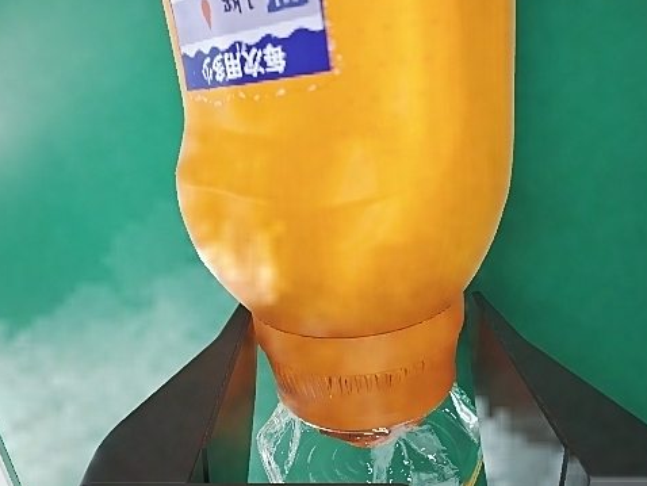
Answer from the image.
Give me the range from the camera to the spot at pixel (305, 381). 6.5 in
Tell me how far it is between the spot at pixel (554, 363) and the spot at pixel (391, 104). 2.8 in
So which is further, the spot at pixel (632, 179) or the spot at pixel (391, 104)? the spot at pixel (632, 179)
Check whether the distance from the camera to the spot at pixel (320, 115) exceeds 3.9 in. yes
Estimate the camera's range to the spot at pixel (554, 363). 6.1 in
